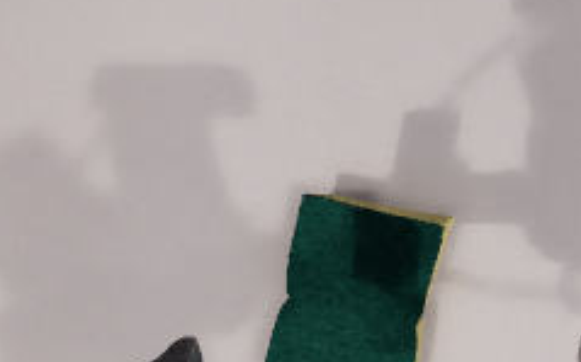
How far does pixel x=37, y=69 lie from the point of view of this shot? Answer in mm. 307 millimeters
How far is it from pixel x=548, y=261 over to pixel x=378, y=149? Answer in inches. 4.2 inches
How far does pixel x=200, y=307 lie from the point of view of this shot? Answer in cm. 26.2 centimeters
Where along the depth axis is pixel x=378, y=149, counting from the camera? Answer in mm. 229 millimeters
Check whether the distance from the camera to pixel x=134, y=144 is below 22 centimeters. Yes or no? no
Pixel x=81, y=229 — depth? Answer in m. 0.291 meters
